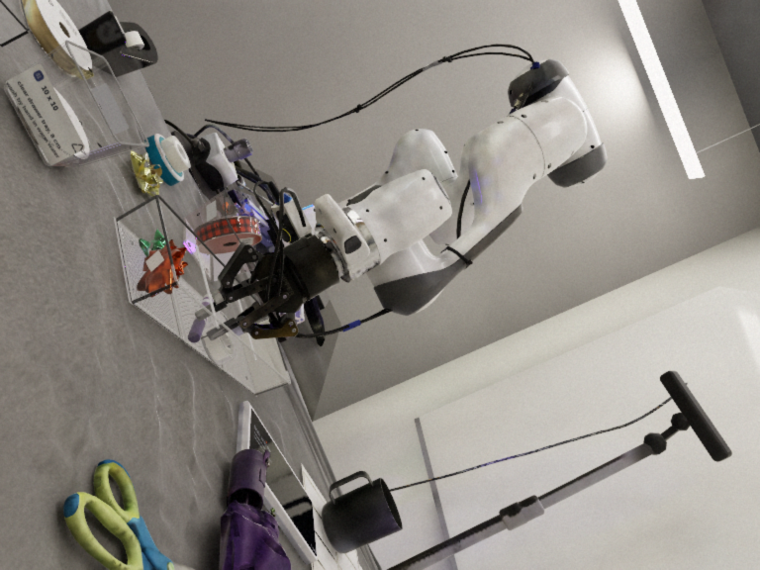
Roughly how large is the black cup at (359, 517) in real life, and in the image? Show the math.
Physical span ~ 10.2 cm
Endpoints: (343, 478), (370, 543)
Span in pixels = sqrt((370 - 343)**2 + (543 - 478)**2) = 70 px
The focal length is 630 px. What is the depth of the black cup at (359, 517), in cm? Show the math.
Depth = focal length * physical span / span in pixels = 630 * 10.2 / 70 = 91.8 cm
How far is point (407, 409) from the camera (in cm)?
252.0
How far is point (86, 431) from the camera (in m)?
0.471
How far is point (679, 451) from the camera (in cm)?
136.9
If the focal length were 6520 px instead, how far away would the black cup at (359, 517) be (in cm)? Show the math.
Depth = focal length * physical span / span in pixels = 6520 * 10.2 / 70 = 950.1 cm
